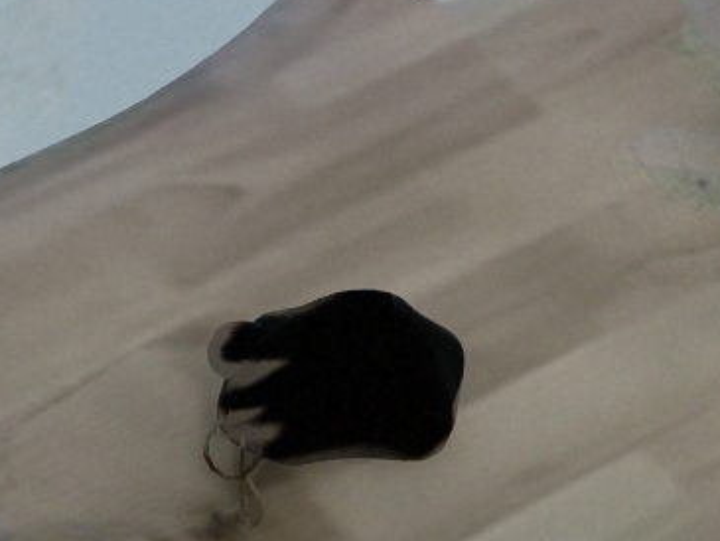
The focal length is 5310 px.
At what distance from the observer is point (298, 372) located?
117.77 inches

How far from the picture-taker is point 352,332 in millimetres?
2990

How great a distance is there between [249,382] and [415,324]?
99 mm

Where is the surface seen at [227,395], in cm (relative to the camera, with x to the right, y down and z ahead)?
(-7.5, 7.1, 301.2)

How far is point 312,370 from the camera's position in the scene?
2.991 meters

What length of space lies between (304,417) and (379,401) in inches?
1.74

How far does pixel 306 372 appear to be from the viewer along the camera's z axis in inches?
117.75

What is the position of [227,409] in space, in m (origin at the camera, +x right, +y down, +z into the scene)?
(-0.075, 0.079, 3.013)

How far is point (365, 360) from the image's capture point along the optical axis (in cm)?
299.8

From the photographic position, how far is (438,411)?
3.033 meters

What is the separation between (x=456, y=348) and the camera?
3047mm

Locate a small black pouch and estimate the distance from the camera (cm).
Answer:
(383, 362), 300.2 cm

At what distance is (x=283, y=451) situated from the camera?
3.015 m

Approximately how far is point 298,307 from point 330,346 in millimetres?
34
